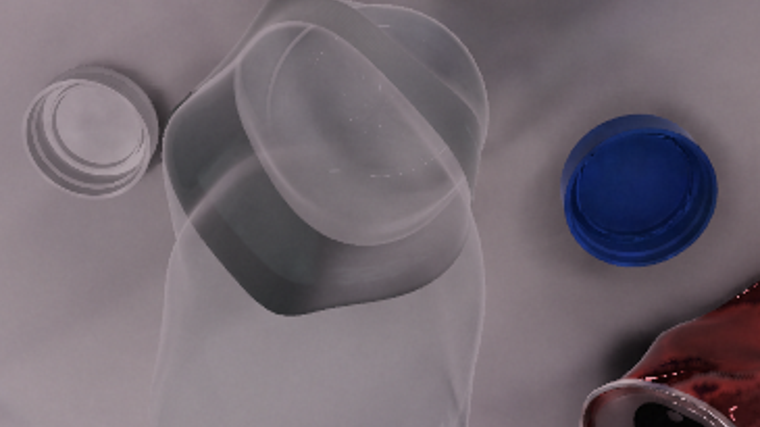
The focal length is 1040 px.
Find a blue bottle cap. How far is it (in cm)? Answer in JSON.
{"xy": [659, 171], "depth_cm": 27.8}
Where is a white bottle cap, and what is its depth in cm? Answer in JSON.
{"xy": [73, 136], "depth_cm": 27.3}
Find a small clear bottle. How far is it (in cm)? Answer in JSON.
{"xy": [302, 419], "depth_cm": 12.5}
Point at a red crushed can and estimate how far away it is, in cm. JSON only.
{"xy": [727, 409], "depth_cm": 25.9}
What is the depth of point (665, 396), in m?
0.265
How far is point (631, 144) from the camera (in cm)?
27.5
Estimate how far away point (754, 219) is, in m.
0.287
